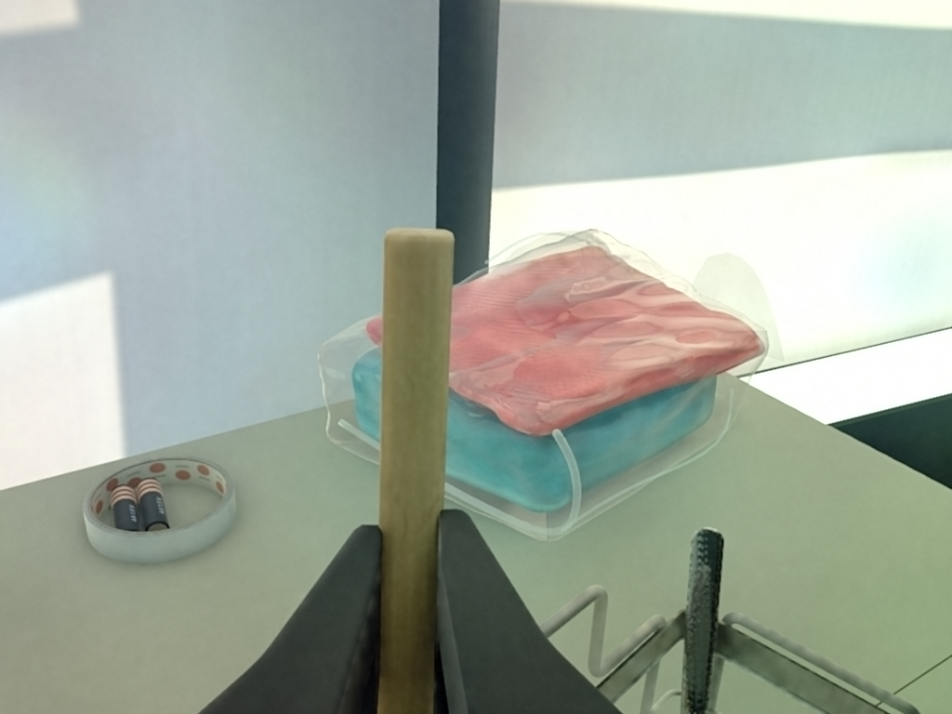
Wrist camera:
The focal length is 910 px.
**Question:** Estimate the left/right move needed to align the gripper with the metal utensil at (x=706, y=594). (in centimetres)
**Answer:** Right: 7.9cm

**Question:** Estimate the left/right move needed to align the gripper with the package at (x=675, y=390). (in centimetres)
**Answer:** Right: 13.8cm

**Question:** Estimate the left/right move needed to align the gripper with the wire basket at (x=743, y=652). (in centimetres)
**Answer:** Right: 8.9cm

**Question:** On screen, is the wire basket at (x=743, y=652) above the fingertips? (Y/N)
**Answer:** N

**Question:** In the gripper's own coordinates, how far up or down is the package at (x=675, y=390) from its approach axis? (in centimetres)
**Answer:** Down: 21.2cm

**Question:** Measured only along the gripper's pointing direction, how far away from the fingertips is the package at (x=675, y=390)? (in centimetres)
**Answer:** About 36.8cm

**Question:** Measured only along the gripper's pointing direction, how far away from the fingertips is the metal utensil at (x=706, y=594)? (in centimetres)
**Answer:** About 11.1cm

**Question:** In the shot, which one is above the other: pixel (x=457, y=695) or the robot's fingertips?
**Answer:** The robot's fingertips

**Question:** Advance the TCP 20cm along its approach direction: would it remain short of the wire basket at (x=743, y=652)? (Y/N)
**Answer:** N

